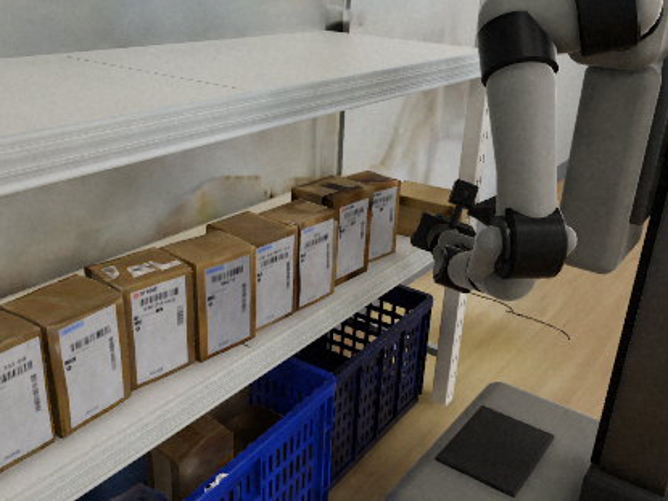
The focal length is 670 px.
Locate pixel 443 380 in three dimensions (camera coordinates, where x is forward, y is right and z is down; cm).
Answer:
(165.5, 26.8, 32.0)

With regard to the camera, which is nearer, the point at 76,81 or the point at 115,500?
the point at 76,81

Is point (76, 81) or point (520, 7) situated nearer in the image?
point (520, 7)

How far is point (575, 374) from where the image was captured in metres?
1.838

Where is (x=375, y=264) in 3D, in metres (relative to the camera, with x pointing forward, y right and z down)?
(1.234, 0.076, 0.026)

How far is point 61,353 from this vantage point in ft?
2.377

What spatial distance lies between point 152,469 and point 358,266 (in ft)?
1.528

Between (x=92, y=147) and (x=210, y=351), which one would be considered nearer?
(x=92, y=147)

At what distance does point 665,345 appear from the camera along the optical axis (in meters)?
0.945

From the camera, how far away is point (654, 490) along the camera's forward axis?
1.020m

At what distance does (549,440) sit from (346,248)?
53.1 centimetres

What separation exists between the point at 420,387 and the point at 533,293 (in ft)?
2.579

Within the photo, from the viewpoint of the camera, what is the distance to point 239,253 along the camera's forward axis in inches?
35.48

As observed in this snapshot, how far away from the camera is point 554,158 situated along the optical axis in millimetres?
755

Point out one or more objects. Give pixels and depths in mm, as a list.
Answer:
- blue plastic crate (324, 384): 1165 mm
- brown box (76, 345): 739 mm

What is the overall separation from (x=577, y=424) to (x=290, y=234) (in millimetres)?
722

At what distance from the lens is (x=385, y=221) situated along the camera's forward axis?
1.231 meters

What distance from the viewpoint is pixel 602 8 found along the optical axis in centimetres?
72.5
